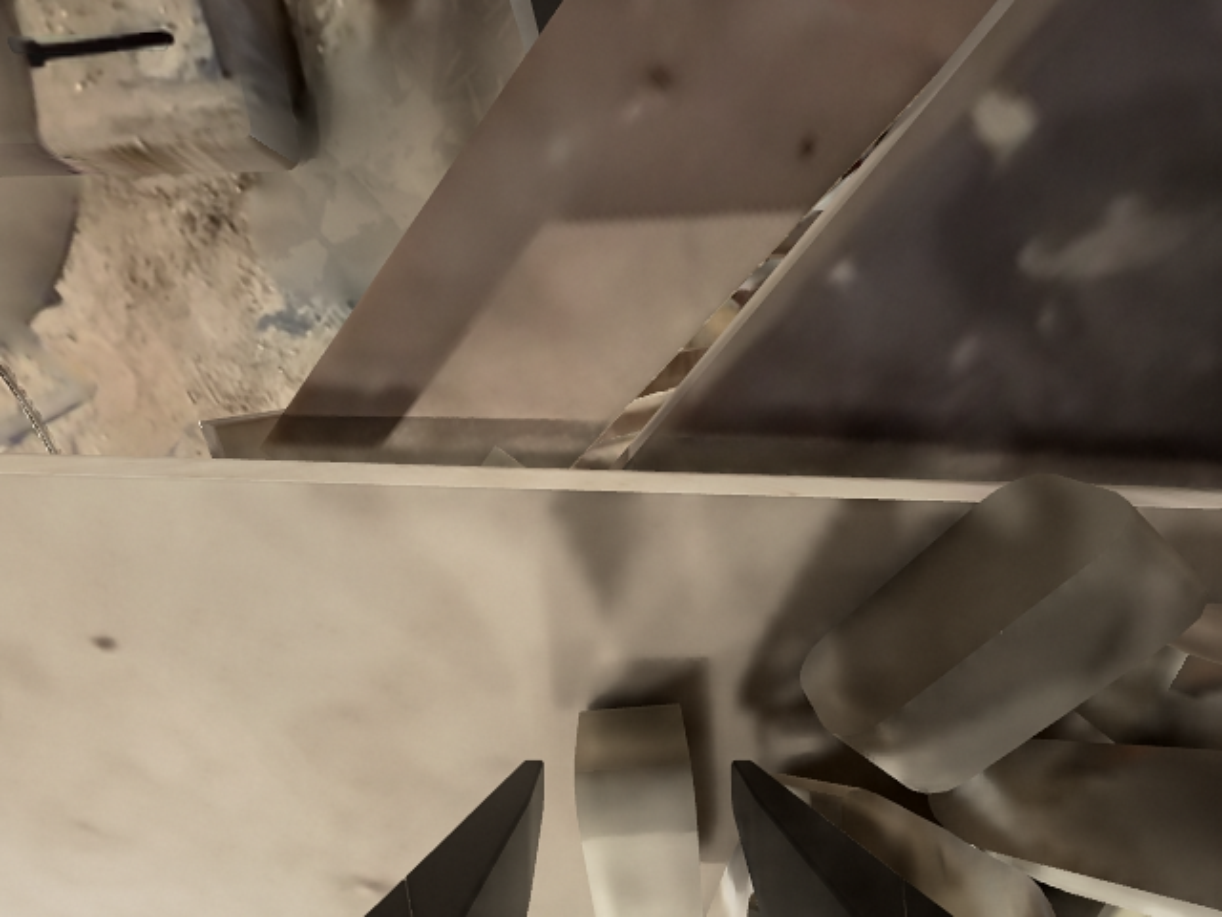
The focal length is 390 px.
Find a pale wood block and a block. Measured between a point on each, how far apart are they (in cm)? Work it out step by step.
Pale wood block: at (659, 828), depth: about 7.6 cm
Block: at (904, 684), depth: about 6.9 cm
Offset in the image plane: about 5.3 cm
Depth offset = 7.6 - 6.9 = 0.7 cm
Total distance = sqrt(offset in the image plane^2 + depth offset^2) = sqrt(5.3^2 + 0.7^2) = 5.3 cm
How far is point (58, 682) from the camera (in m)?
0.093
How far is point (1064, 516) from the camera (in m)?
0.066
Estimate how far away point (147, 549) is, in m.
0.083
